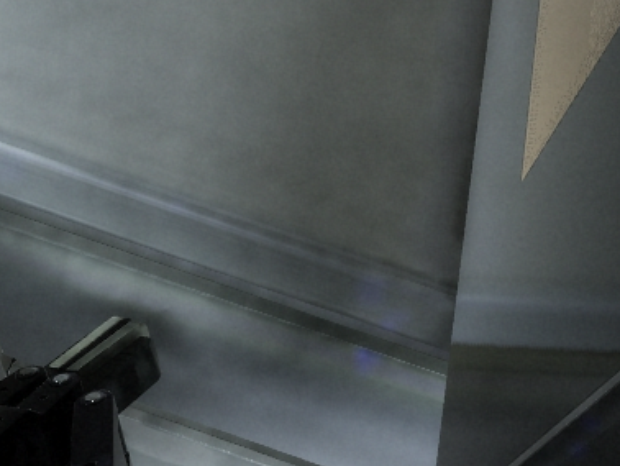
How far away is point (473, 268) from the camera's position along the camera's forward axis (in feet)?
1.01

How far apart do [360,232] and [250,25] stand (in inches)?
2.80

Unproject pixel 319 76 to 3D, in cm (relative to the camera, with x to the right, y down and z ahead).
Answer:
(0.3, -4.5, 35.9)

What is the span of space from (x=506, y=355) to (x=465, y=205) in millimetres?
101

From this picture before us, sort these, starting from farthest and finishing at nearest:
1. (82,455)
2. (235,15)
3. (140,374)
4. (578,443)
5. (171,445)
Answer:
(171,445) → (140,374) → (235,15) → (82,455) → (578,443)

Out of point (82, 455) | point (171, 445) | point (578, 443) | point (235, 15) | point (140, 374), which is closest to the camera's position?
point (578, 443)

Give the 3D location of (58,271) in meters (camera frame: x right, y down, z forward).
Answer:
(-0.086, 0.013, 0.422)

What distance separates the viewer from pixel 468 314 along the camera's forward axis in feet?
0.99

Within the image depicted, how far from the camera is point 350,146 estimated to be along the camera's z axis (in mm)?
351

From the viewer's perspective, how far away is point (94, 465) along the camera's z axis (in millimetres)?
334

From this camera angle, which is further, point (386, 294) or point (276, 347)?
point (276, 347)

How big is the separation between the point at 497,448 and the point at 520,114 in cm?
8.2

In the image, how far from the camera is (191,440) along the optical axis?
0.57 m

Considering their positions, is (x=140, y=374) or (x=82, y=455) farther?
(x=140, y=374)

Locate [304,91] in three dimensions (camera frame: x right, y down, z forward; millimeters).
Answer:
(-2, -40, 356)

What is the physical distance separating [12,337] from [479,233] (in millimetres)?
267

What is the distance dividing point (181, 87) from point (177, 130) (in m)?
0.01

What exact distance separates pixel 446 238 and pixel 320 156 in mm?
42

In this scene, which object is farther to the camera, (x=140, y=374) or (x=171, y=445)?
(x=171, y=445)

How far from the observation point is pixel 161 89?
1.152 ft

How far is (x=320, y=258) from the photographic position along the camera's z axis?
1.119 feet

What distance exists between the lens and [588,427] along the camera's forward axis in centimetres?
19.9

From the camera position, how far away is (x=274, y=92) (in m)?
0.35
